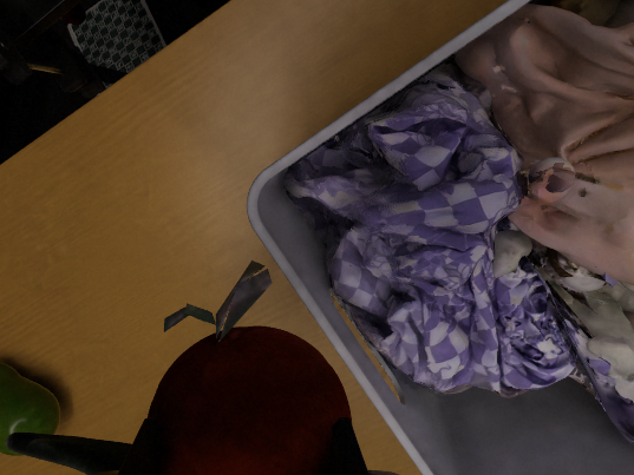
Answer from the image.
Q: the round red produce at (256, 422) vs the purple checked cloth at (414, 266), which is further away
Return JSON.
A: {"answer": "purple checked cloth"}
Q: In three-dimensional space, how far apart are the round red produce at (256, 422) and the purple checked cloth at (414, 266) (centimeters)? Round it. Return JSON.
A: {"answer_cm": 19}
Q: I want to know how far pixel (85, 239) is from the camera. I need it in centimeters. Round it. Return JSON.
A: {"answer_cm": 46}
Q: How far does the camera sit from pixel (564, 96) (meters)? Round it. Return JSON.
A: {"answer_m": 0.29}
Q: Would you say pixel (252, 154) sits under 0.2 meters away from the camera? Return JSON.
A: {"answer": false}
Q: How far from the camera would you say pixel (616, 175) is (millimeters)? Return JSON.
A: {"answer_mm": 283}
